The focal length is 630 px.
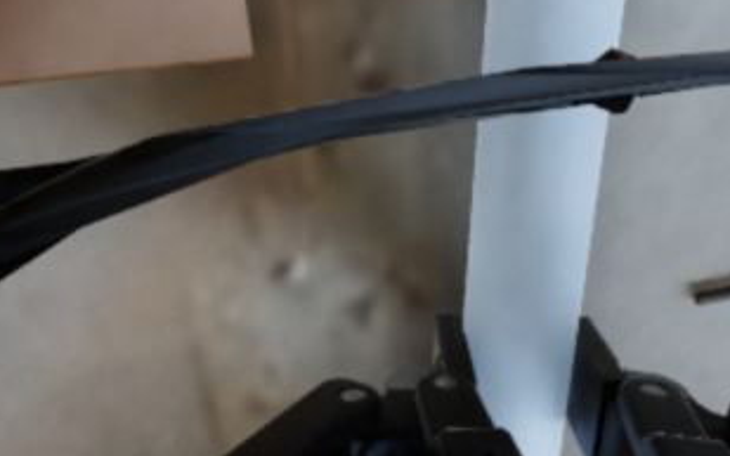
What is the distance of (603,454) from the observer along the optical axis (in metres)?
0.13

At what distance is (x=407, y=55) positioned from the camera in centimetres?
16.2

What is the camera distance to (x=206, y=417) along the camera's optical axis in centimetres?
19.2

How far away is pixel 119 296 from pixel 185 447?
53 millimetres

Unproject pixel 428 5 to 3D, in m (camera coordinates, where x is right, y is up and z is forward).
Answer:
(0.015, 0.054, 0.159)

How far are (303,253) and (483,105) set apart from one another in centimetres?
11.6

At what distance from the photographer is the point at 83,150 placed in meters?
0.17

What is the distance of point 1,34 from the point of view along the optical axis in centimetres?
7.9

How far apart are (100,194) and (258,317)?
0.13 metres

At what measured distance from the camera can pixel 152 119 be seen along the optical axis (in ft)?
0.56

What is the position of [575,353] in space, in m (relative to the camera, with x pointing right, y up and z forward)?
(0.050, -0.030, 0.151)

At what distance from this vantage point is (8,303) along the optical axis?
18.6cm

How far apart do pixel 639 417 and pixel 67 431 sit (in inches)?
6.67

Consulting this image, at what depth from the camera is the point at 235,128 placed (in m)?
0.06

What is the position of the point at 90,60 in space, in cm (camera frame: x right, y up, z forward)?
(-4.0, 2.4, 9.3)

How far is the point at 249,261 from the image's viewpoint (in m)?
0.18

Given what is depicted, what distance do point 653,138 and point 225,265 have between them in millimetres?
119
